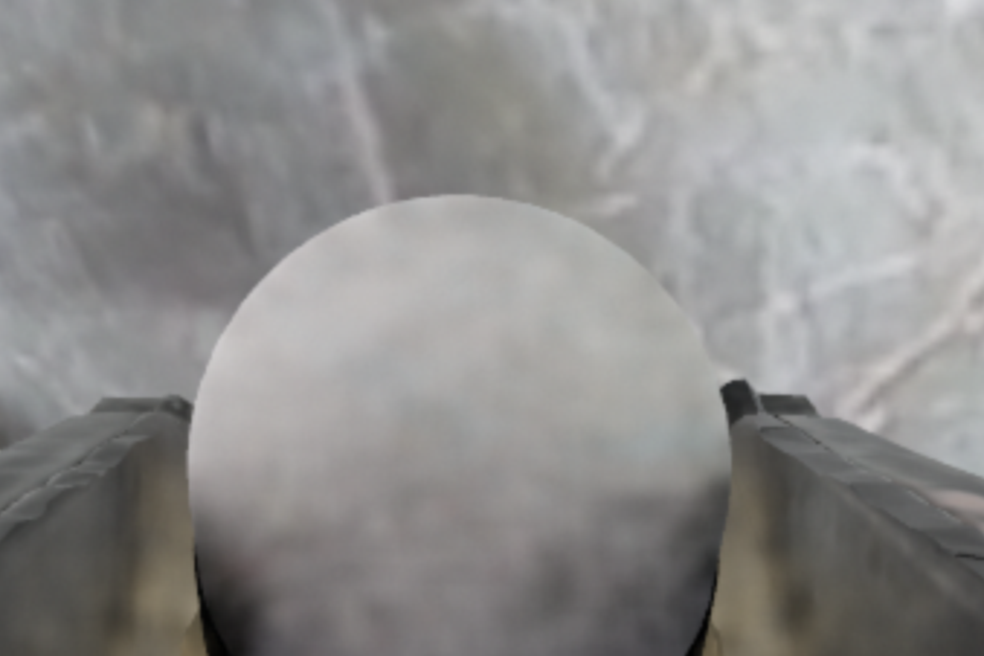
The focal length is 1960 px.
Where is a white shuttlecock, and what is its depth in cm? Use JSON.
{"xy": [442, 535], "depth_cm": 8.2}
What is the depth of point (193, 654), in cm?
11.1
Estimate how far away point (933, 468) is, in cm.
9.1
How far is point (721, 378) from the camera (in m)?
0.19
